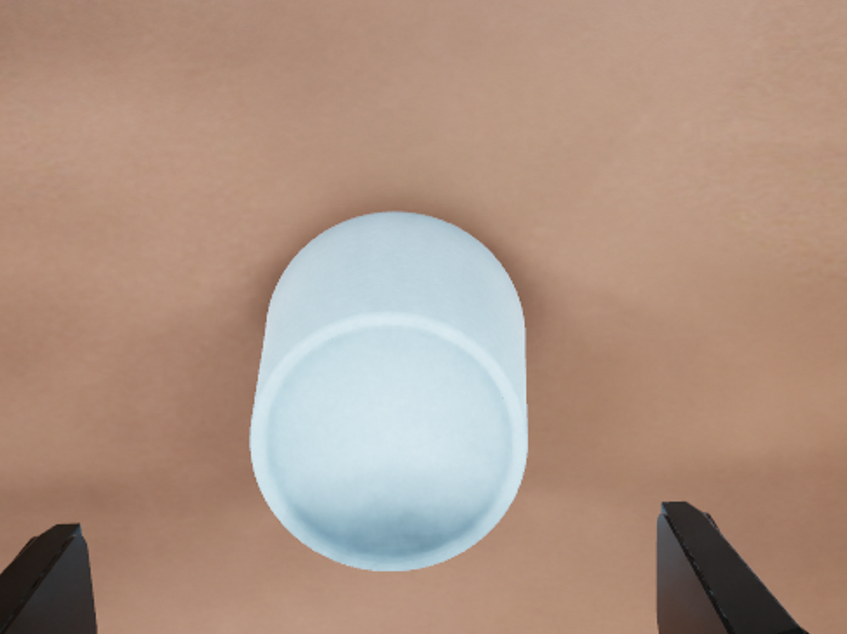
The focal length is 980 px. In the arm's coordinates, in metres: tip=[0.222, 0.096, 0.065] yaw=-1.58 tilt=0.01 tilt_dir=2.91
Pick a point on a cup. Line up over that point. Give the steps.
Cup: pixel (434, 429)
Going straight down, the gripper lands at: (385, 434)
Offset right in the picture ~ 0.010 m
Offset up in the picture ~ 0.001 m
Picture right, in the arm's axes = (cos(yaw), sin(yaw)) = (cos(-1.58), sin(-1.58)) = (-0.009, -1.000)
Picture up, in the arm's axes = (-sin(yaw), cos(yaw)) = (1.000, -0.009)
Move = offset right * picture right + offset up * picture up = 0.010 * (-0.009, -1.000) + 0.001 * (1.000, -0.009) = (0.001, -0.010) m
Target = tip + move = (0.222, 0.096) + (0.001, -0.010) = (0.223, 0.086) m
Distance to move = sqrt(0.001**2 + (-0.010)**2) = 0.010 m
Already lined up (within 0.02 m)? 0.010 < 0.02, so yes
